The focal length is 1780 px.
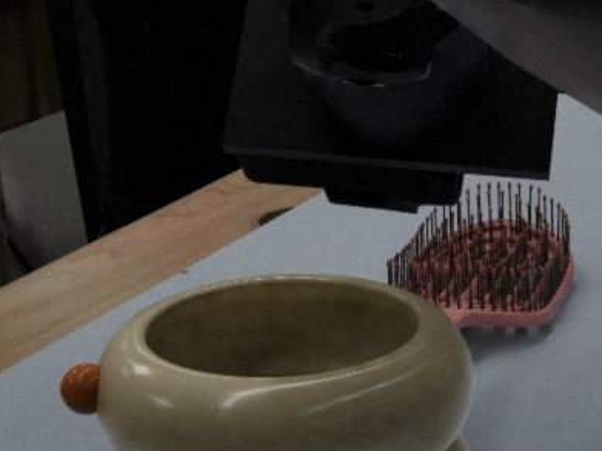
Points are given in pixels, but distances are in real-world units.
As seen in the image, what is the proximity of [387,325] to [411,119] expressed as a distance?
6.2cm

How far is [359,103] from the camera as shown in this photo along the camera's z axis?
526 millimetres

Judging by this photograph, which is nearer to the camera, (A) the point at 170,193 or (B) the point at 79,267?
(B) the point at 79,267

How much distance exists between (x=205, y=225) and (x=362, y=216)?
0.104 m

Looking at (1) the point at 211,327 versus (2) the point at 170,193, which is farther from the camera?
(2) the point at 170,193

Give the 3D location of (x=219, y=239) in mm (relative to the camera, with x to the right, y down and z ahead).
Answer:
(-43, 7, 945)

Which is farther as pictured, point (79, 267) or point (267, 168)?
point (79, 267)

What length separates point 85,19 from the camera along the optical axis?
2.032m

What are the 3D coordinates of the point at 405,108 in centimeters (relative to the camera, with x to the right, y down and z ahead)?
(3.1, -3.5, 52.6)

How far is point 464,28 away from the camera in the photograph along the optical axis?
49.5cm

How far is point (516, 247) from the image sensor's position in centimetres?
77.2

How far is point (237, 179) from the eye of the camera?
41.49 inches

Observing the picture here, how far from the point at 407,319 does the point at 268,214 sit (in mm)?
469

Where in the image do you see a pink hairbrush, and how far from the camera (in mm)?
(491,254), 803 mm

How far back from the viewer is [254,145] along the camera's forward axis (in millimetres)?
556

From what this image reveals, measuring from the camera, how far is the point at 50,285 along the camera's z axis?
887 millimetres

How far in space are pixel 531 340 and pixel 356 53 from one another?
0.916ft

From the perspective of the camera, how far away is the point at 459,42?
0.506 m
